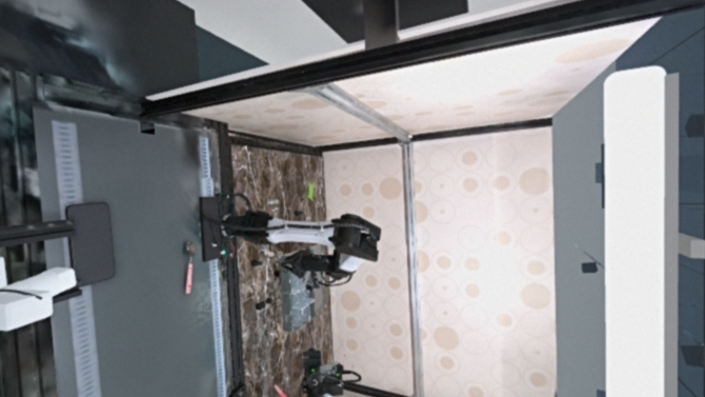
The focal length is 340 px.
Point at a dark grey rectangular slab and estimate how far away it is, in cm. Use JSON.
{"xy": [99, 237], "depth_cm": 68.7}
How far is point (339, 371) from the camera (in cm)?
126.2
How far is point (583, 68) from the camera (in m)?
0.710
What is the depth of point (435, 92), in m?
0.822
